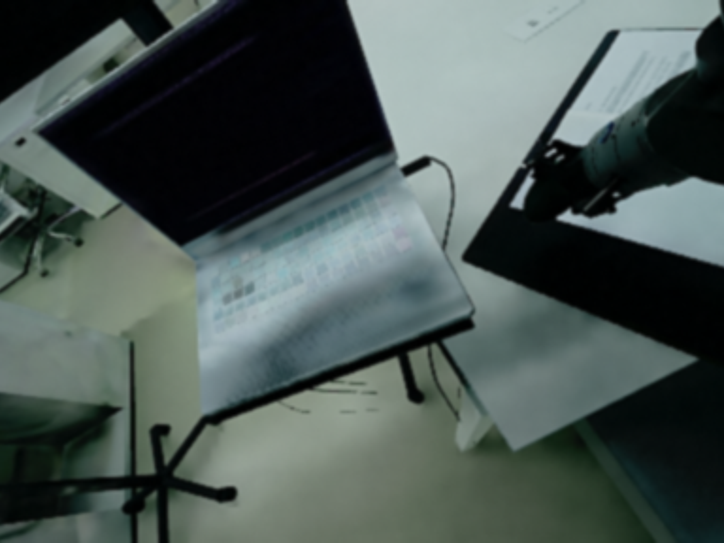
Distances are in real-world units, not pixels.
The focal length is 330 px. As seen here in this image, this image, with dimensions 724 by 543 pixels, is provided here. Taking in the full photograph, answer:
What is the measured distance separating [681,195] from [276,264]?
1.719ft

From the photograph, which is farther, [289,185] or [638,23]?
[638,23]

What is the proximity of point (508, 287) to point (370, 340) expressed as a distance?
0.227 m

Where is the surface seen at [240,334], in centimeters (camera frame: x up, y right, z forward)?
(-8.4, -16.4, 42.6)

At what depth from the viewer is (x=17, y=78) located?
211 millimetres

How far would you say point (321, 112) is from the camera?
0.386 metres

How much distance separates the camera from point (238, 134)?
37.8 cm

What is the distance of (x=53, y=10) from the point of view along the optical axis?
0.194m

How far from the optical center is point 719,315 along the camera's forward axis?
1.295 ft

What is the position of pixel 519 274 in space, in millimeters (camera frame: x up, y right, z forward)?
(-4, 212, 482)

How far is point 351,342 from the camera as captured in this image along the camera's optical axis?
37.7 cm

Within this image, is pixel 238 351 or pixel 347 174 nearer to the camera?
pixel 238 351

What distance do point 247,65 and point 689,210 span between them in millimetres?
542

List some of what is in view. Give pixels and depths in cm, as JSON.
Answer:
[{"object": "laptop", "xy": [253, 170], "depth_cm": 41.7}]

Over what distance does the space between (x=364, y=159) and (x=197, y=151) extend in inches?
8.33

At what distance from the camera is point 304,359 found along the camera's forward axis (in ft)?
1.261

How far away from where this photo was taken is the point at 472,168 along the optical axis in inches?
23.22

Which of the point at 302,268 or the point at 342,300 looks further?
the point at 302,268
